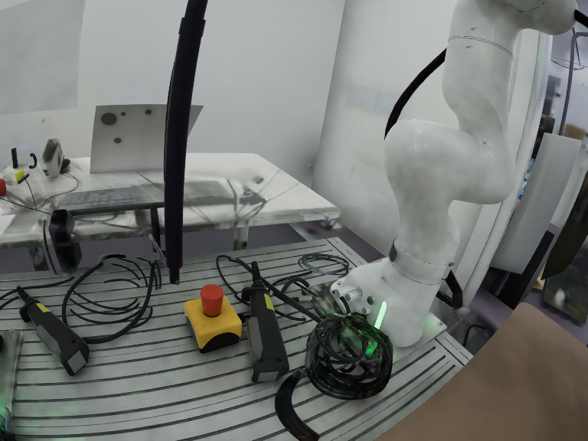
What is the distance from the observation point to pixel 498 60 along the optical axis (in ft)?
0.91

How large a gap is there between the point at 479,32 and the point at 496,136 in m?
0.15

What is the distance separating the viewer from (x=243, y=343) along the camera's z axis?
1.479 feet

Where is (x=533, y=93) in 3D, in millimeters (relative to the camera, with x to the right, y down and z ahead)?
(1399, -745, 1115)

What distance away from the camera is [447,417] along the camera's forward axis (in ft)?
0.74

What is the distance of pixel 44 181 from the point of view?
67.5 centimetres

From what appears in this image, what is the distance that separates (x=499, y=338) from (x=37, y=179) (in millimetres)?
1300

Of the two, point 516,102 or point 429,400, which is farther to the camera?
point 516,102

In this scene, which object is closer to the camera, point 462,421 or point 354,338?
point 462,421

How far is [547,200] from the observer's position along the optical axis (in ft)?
3.81

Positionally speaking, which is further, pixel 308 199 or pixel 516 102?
pixel 516 102

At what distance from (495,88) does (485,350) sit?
1.235 feet

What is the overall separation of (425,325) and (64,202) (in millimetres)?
915

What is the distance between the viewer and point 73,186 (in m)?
0.68

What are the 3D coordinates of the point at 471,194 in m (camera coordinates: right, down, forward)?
(0.269, -0.039, 0.371)

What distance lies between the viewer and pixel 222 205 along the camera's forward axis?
0.73 m

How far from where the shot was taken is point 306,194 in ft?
3.03
